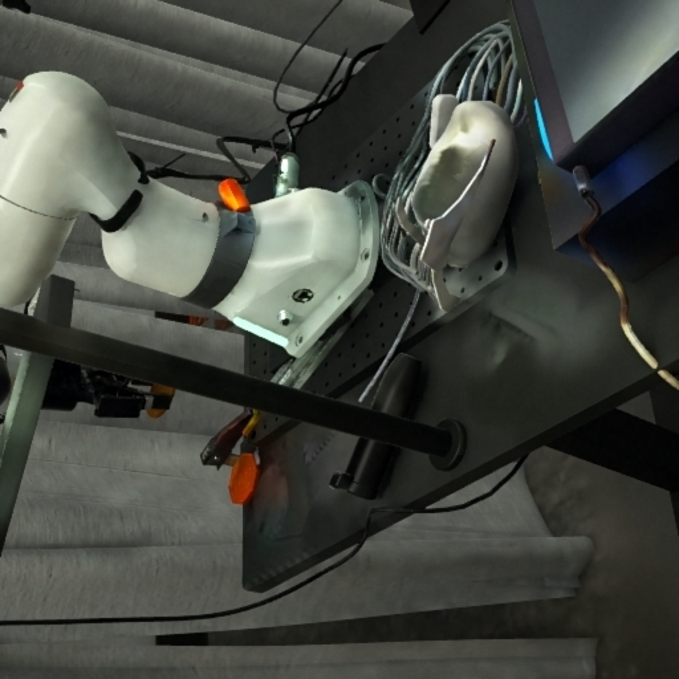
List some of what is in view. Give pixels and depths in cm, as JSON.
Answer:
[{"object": "white headset", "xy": [470, 137], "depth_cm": 103.0}, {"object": "black cylinder", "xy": [366, 487], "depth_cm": 112.4}, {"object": "octagonal orange lid", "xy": [238, 492], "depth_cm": 138.6}]

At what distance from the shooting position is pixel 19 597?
145.8 cm

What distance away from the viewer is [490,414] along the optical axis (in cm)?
103.9

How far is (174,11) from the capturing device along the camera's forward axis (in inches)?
87.04

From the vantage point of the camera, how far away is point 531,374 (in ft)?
3.303

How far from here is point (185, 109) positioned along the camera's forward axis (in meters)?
2.159

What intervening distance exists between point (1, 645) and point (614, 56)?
3.549ft

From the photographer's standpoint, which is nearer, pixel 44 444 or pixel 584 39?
pixel 584 39

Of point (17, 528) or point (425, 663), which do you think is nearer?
point (17, 528)

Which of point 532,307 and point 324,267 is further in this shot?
point 324,267

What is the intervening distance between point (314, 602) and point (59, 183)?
86.0 centimetres

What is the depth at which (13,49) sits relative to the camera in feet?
6.394

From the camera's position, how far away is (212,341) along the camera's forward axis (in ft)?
6.193

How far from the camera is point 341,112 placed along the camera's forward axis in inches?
56.91

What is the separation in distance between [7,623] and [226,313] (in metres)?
0.407

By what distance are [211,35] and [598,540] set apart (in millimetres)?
1234

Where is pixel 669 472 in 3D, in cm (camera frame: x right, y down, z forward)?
(50.6, 20.5, 172.3)

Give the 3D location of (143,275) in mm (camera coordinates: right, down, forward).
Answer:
(-207, -68, 1188)
